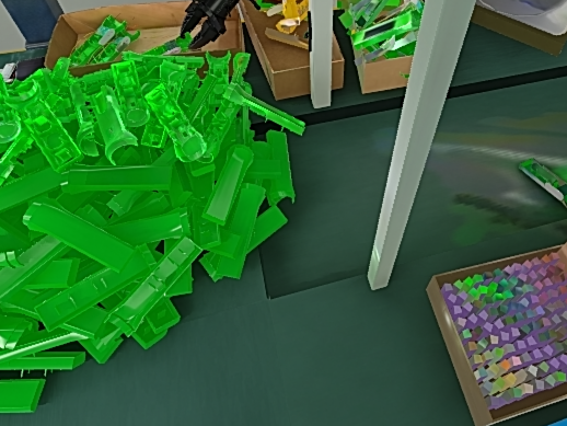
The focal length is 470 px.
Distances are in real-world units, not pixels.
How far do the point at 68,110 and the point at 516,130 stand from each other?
95.3 cm

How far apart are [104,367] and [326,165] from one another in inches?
21.07

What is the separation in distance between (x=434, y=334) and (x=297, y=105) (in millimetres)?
570

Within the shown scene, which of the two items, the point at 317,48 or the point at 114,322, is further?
the point at 317,48

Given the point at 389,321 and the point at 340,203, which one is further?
the point at 340,203

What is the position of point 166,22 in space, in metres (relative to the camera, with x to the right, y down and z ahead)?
(-0.295, -0.509, 1.216)

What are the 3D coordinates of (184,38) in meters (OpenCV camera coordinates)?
(-0.236, -0.442, 1.152)

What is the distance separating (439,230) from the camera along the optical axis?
954mm

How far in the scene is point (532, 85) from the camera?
1.109 metres

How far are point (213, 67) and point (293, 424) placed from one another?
698 mm

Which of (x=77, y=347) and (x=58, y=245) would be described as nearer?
(x=58, y=245)

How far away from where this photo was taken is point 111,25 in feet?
3.936

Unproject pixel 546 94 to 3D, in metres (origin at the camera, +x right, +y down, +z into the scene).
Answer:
(0.690, -0.309, 1.093)

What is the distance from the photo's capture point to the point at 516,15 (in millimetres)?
1093

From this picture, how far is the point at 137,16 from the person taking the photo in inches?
47.24

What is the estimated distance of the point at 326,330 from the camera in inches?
33.50

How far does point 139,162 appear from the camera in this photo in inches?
37.26

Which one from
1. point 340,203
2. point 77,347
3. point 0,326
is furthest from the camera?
point 340,203

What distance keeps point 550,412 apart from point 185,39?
1.072 m

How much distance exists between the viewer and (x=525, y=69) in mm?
1086

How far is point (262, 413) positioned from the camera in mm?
807

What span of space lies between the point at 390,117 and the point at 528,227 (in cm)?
39.7

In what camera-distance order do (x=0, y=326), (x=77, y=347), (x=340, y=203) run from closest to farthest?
(x=0, y=326), (x=77, y=347), (x=340, y=203)
